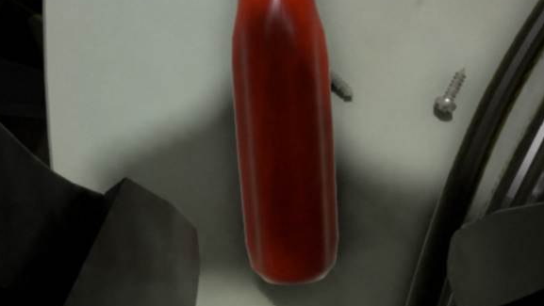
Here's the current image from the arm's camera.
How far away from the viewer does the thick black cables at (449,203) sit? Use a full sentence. By my estimate, the thick black cables at (449,203) are 0.168 m from the camera.
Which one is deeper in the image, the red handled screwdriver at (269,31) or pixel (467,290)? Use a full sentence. Between pixel (467,290) and the red handled screwdriver at (269,31), the more distant from the lens is the red handled screwdriver at (269,31).
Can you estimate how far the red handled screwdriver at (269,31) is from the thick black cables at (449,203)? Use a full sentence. In the real scene, the thick black cables at (449,203) and the red handled screwdriver at (269,31) are separated by 0.074 m, point to point.
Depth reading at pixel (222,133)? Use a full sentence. The camera depth at pixel (222,133) is 0.176 m.
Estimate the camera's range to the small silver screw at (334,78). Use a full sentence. The small silver screw at (334,78) sits 0.171 m from the camera.
